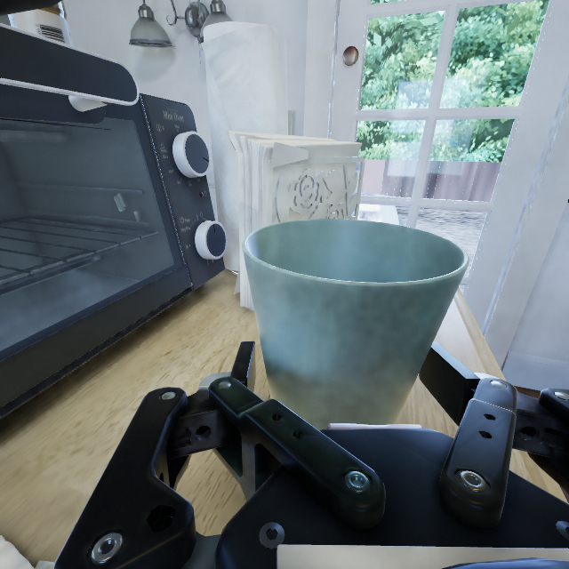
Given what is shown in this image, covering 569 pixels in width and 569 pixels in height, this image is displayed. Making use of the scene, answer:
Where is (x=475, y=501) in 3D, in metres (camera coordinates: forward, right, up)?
(0.061, 0.039, -0.044)

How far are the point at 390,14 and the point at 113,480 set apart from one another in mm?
1557

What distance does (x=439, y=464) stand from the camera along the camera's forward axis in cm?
7.7

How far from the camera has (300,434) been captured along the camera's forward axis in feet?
0.26

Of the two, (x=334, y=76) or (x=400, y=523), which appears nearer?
(x=400, y=523)

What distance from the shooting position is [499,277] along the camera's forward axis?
137.0 centimetres

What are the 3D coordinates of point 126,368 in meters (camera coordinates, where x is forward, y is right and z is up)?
(0.242, -0.129, -0.068)

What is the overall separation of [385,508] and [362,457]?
0.047 feet

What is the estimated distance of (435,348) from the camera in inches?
5.61

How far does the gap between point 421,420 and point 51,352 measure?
24.7 centimetres

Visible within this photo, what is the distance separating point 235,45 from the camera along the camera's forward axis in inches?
11.23

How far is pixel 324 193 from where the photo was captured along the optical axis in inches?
12.39

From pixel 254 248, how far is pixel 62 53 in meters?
0.15

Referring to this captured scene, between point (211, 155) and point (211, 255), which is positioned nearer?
point (211, 255)

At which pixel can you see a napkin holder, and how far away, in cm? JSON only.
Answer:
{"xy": [281, 205], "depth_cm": 27.5}

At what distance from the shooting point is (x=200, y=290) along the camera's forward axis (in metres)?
0.38

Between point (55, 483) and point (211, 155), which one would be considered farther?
point (211, 155)

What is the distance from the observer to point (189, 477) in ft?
0.53
